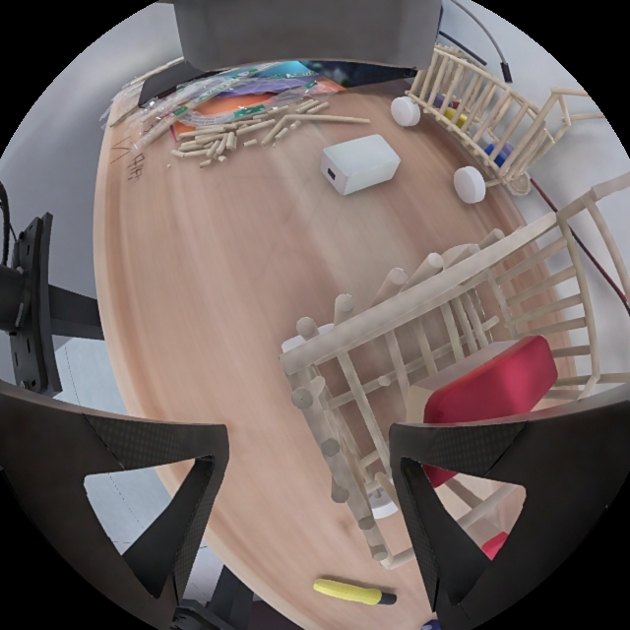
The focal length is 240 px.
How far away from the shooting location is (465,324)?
11.3cm

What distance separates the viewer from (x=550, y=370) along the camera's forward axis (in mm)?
72

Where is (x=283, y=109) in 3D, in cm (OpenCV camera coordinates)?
(-2.9, -18.3, 16.1)

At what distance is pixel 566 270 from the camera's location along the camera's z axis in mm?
63

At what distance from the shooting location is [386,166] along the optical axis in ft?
0.462

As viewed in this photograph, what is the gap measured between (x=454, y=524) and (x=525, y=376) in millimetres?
66

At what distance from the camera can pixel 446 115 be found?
0.134 metres

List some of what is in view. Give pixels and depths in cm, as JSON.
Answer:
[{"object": "white box", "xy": [369, 153], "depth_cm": 13.8}, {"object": "stick cart", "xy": [485, 256], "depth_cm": 5.5}, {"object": "wrapper", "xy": [193, 120], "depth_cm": 15.6}]

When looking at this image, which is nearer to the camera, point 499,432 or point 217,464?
point 499,432

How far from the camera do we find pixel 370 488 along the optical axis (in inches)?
3.89

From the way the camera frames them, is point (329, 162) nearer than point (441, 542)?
No

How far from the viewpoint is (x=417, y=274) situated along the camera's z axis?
6.5cm

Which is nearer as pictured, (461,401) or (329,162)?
(461,401)

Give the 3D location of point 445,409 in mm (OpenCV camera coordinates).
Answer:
(43, 31, 67)

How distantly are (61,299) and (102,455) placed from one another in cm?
30.2

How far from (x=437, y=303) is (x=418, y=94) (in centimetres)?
20.8

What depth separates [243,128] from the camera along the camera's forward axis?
15.4 centimetres

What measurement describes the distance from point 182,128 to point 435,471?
11.94 inches
